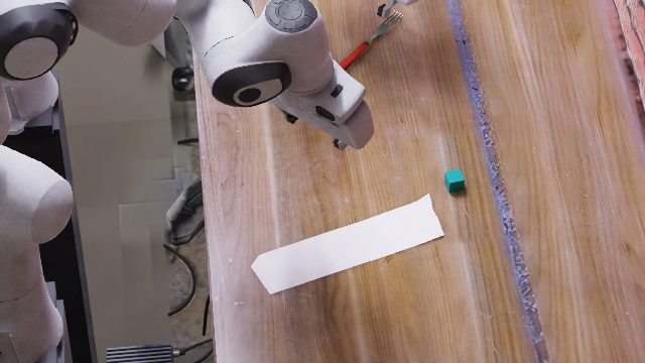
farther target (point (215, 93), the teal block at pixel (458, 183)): The teal block at pixel (458, 183).
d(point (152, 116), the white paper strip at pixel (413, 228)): 4.9 feet.
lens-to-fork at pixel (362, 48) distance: 10.5 feet.
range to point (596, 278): 9.4 feet.
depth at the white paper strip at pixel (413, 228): 9.6 feet.
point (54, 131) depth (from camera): 10.1 feet.
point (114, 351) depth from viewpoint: 11.2 feet.
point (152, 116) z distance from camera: 14.1 feet.
